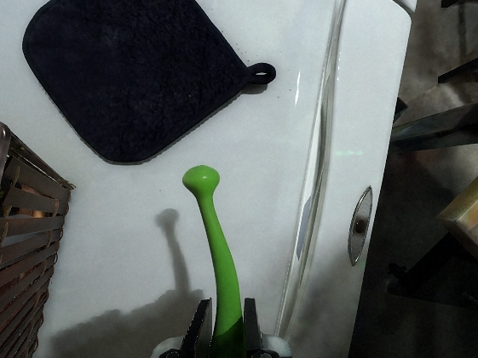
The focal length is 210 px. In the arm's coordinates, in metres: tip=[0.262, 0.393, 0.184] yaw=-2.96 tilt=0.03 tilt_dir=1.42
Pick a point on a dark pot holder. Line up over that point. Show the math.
Dark pot holder: pixel (150, 45)
Spot straight below the gripper: (235, 256)
Offset right in the image ≈ -0.075 m
Offset up in the image ≈ 0.198 m
Image right, in the arm's axes = (cos(yaw), sin(yaw)) = (cos(-2.96), sin(-2.96)) = (-0.984, -0.181)
Image up, in the arm's axes = (-sin(yaw), cos(yaw)) = (0.181, -0.984)
Move = offset right × image right + offset up × image up = -0.075 × (-0.984, -0.181) + 0.198 × (0.181, -0.984) = (0.110, -0.181) m
Goal = tip + move = (0.262, 0.393) + (0.110, -0.181) = (0.372, 0.212) m
Distance to move = √(0.110² + (-0.181)²) = 0.212 m
Lined up already (within 0.02 m)? 0.212 ≥ 0.02, so no
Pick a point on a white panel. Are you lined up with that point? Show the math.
White panel: pixel (342, 247)
Spot straight below the gripper: (235, 256)
Offset right in the image ≈ 0.125 m
Offset up in the image ≈ -0.005 m (as if seen from straight overhead; perspective puts the point's pixel above the landing spot)
Image right, in the arm's axes = (cos(yaw), sin(yaw)) = (cos(-2.96), sin(-2.96)) = (-0.984, -0.181)
Image up, in the arm's axes = (-sin(yaw), cos(yaw)) = (0.181, -0.984)
Move = offset right × image right + offset up × image up = 0.125 × (-0.984, -0.181) + (-0.005) × (0.181, -0.984) = (-0.124, -0.018) m
Goal = tip + move = (0.262, 0.393) + (-0.124, -0.018) = (0.138, 0.375) m
Distance to move = √((-0.124)² + (-0.018)²) = 0.125 m
Lined up (within 0.02 m)? 0.125 ≥ 0.02, so no
